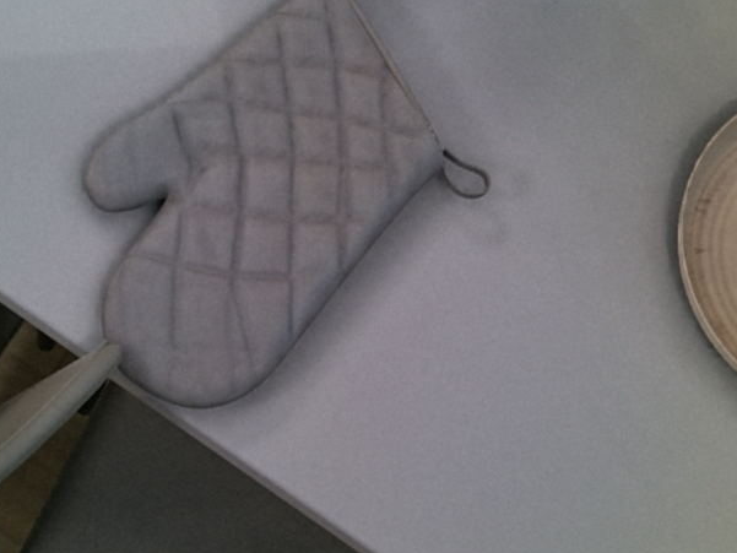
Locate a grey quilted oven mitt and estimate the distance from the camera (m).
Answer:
(199, 334), 1.702 m

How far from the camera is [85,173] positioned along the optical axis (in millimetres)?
1730

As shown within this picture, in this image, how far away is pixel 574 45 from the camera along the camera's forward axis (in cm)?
185.8

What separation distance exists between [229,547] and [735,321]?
444 mm

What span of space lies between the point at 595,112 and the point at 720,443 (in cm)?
23.5

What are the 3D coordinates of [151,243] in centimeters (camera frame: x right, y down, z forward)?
(-13.4, -2.0, 171.4)

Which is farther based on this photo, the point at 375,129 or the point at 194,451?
the point at 194,451

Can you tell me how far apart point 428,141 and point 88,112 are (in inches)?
8.54

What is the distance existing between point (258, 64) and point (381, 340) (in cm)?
19.2

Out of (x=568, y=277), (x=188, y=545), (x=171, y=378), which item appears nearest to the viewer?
(x=171, y=378)

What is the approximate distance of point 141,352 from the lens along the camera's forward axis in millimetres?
1691

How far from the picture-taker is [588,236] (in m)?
1.819

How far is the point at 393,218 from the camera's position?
5.790 feet

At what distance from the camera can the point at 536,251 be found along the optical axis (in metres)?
1.807

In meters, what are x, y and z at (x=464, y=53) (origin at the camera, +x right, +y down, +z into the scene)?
(0.063, -0.147, 1.837)

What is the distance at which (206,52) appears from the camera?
1.794 metres

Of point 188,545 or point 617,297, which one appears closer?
point 617,297

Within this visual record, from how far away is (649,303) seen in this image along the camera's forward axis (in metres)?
1.815
